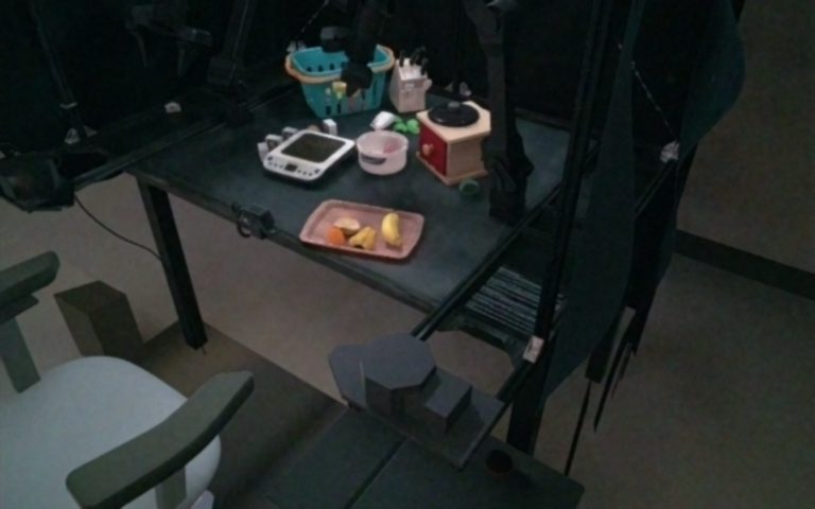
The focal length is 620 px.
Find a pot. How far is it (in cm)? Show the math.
Position in the image: (393, 160)
Edge pixels: (358, 152), (406, 152)
Size in the image = 406 − 358 = 48 px
True size ≈ 10.7 cm
Depth = focal length × true size ÷ size in the image = 620 × 10.7 ÷ 48 = 138.2 cm
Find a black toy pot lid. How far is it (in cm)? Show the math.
Position in the image: (444, 115)
Edge pixels: (427, 114), (479, 114)
Size in the image = 479 − 427 = 52 px
True size ≈ 11.3 cm
Depth = focal length × true size ÷ size in the image = 620 × 11.3 ÷ 52 = 134.7 cm
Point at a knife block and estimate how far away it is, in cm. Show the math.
Position in the image: (403, 101)
Edge pixels: (405, 112), (409, 65)
Size in the image = √((409 − 405)² + (112 − 65)²) = 47 px
True size ≈ 12.0 cm
Depth = focal length × true size ÷ size in the image = 620 × 12.0 ÷ 47 = 158.3 cm
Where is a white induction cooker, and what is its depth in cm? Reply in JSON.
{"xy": [291, 160], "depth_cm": 136.6}
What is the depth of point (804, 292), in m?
2.197
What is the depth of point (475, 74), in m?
1.654
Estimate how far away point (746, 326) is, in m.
2.091
